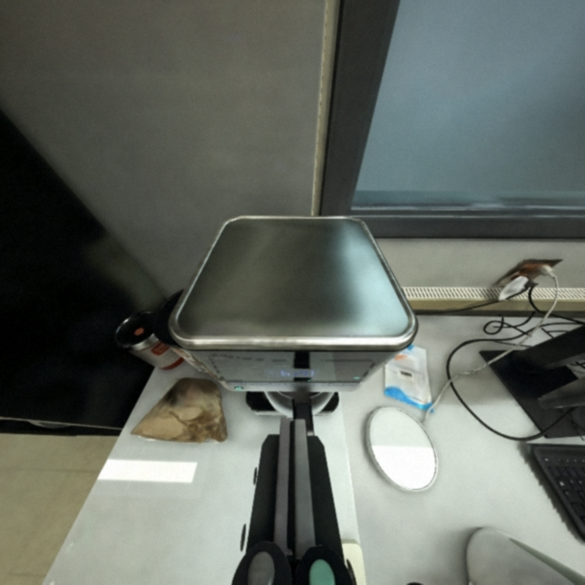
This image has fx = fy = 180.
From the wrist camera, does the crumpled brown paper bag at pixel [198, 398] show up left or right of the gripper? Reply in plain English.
Pretty sure it's left.

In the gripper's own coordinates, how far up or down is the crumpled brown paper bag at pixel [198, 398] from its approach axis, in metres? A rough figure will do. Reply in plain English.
The gripper should go 0.17 metres down.

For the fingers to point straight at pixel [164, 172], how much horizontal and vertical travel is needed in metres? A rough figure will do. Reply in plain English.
Slide 0.21 metres left and 0.25 metres up.

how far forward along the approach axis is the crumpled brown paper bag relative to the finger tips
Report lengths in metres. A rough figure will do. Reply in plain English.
Around 0.27 metres forward.

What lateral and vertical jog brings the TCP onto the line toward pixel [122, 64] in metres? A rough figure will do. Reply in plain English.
Shift 0.20 metres left and 0.33 metres up.

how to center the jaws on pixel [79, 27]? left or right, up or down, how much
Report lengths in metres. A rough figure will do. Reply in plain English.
Correction is 0.23 metres left and 0.35 metres up.

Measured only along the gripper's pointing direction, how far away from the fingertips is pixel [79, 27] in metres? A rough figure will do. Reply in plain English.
Pixel [79, 27] is 0.13 metres ahead.

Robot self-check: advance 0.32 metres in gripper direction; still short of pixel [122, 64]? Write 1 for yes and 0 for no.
0

